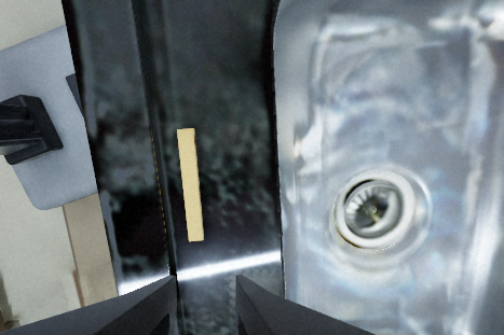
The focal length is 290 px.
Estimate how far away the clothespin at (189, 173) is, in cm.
20.0
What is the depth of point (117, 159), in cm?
18.9
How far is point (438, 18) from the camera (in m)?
0.33
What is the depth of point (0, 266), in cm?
117.4
